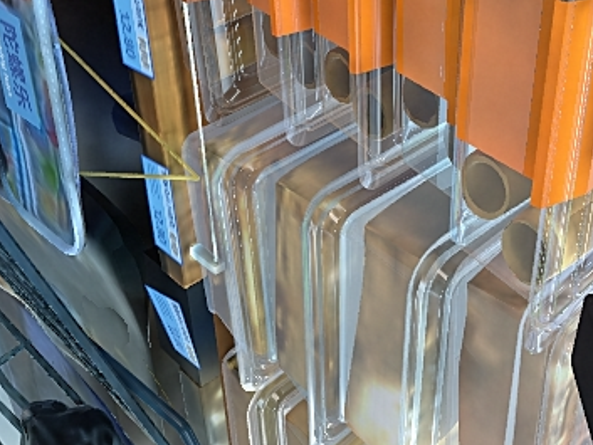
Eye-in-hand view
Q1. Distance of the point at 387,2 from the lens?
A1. Approx. 322 mm.

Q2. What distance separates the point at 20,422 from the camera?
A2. Approx. 660 mm.

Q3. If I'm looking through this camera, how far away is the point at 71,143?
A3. Approx. 586 mm.

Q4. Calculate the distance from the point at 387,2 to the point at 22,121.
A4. Approx. 408 mm.

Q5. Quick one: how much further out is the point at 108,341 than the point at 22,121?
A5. Approx. 280 mm.

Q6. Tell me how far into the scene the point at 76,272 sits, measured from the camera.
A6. Approx. 857 mm.

